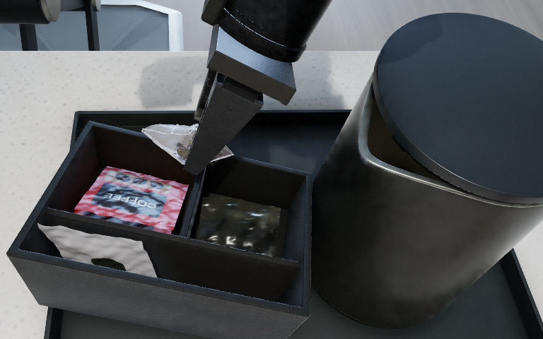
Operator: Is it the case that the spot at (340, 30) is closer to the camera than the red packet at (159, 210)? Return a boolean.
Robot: False
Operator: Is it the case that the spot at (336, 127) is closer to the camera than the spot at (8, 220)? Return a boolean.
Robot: False
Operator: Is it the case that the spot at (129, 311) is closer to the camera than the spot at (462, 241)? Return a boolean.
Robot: False
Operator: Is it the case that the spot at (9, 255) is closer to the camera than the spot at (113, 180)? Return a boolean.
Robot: True
